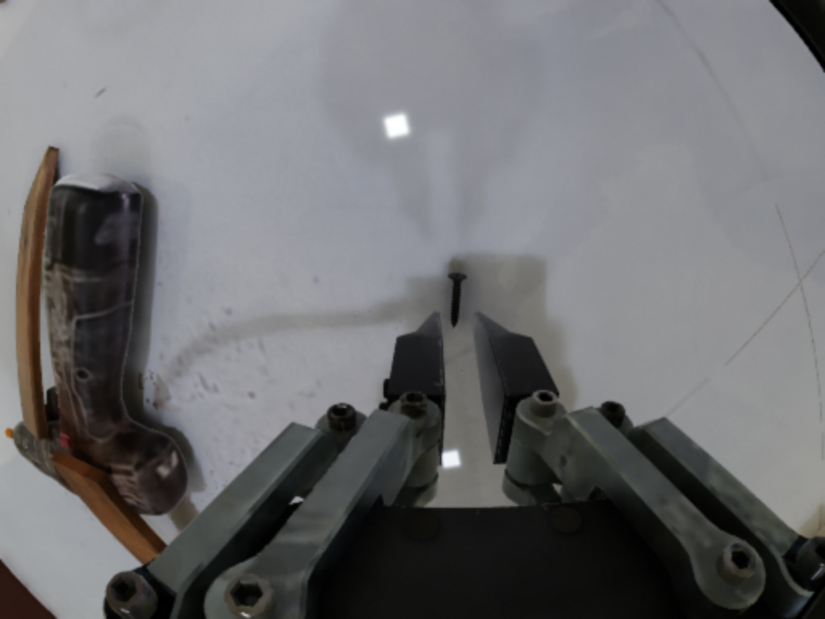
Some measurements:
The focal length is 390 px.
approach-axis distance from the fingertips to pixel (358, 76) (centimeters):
5
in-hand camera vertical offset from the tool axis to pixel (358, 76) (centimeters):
up by 9
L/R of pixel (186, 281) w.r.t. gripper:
left
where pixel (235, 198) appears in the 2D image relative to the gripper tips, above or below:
above
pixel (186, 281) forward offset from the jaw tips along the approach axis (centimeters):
3
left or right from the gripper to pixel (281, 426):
left
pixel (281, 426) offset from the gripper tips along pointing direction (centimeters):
2
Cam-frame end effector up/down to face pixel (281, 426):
down
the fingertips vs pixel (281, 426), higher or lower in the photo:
higher
